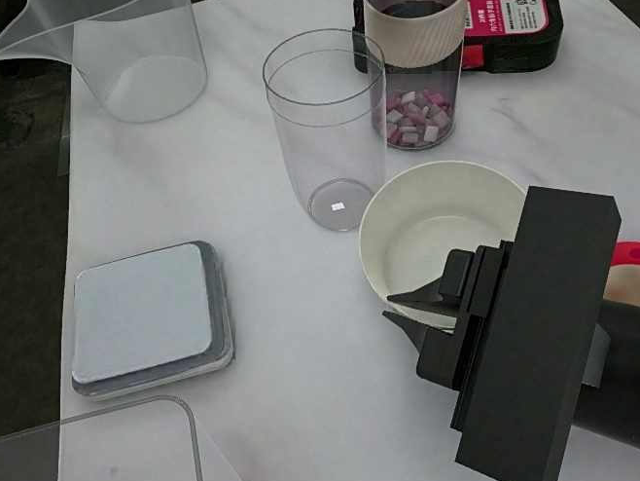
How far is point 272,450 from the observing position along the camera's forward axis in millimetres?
394

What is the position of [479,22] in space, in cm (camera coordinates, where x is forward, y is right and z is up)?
(59.2, 16.5, 22.6)

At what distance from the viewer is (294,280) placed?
0.474m

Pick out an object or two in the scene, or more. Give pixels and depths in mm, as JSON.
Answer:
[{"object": "transparent cup", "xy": [337, 140], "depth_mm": 393}]

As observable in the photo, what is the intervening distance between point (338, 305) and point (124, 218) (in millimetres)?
226

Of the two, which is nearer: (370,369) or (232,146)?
(370,369)

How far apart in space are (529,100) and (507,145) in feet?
0.222

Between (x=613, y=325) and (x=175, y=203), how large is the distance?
1.339 feet

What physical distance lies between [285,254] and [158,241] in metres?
0.120

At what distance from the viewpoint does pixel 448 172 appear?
1.300 feet

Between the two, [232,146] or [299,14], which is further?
[299,14]

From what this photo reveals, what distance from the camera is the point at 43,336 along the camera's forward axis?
1.324m

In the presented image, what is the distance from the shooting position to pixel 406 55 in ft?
1.489

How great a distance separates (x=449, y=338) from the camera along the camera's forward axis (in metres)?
0.236

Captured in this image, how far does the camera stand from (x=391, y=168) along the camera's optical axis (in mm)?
535

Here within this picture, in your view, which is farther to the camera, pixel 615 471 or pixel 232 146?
pixel 232 146

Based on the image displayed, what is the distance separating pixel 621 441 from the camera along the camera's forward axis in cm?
23.2

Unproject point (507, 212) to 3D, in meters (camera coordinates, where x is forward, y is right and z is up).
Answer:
(0.390, 0.127, 0.019)
